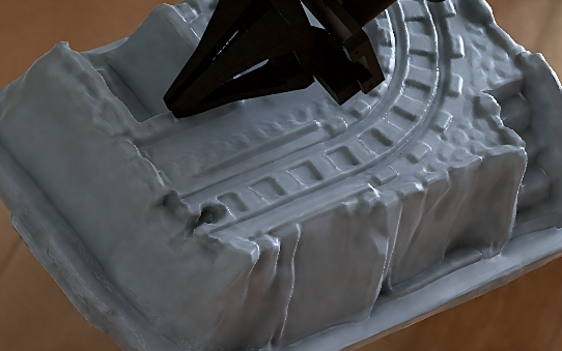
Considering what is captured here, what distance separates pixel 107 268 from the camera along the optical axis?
2.20 metres

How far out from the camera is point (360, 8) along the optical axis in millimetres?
2196

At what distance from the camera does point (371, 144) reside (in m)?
2.24

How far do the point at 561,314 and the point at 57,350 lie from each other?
328 mm

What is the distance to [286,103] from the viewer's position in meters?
2.24

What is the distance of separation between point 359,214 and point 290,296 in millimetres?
58

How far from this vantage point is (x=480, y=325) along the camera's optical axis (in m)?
2.48

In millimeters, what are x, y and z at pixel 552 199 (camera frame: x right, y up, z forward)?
(152, -13, 2325)

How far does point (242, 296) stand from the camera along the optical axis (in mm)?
2174

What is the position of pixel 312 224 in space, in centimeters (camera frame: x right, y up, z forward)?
(1.7, -2.6, 219.0)

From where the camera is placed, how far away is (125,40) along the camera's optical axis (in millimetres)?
2288

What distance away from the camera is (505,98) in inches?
90.90

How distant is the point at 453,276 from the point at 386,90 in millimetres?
109

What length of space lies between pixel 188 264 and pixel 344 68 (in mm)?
140

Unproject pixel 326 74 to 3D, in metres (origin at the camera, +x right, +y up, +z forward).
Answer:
(0.024, 0.054, 2.212)

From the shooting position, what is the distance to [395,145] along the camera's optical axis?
2.24m

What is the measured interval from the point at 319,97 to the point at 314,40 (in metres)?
0.07
